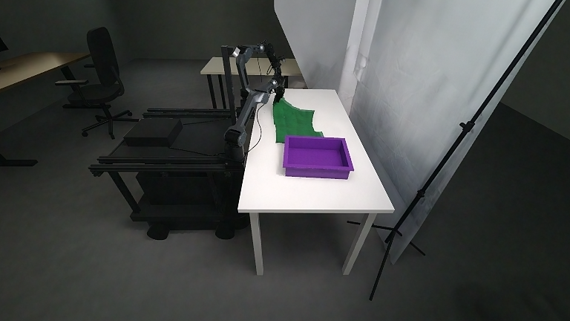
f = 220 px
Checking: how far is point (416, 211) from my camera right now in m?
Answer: 1.27 m
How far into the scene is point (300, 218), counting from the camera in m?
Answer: 1.83 m
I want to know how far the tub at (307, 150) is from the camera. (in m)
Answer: 1.30 m
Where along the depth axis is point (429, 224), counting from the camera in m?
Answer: 1.82 m
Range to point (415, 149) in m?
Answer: 1.25 m
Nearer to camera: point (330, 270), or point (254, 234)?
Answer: point (254, 234)
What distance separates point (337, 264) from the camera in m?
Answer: 1.54 m
